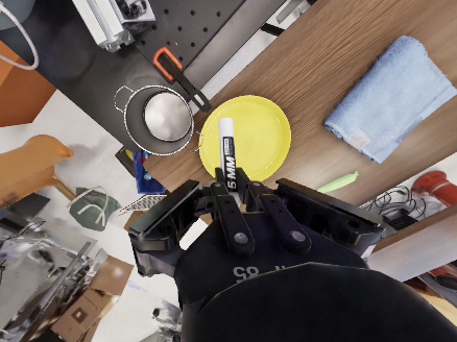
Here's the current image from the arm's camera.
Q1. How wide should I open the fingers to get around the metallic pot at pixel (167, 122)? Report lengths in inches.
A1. A grasp on the metallic pot at pixel (167, 122) requires a jaw opening of about 3.8 inches.

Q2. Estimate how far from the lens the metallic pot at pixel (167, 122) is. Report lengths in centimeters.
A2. The distance between the lens and the metallic pot at pixel (167, 122) is 29.3 centimeters.

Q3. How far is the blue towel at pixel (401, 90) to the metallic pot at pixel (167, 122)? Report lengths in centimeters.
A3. Measured in 3D, the distance from the blue towel at pixel (401, 90) to the metallic pot at pixel (167, 122) is 42.1 centimeters.

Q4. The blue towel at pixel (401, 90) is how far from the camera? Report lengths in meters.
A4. The range from the camera to the blue towel at pixel (401, 90) is 0.290 meters.

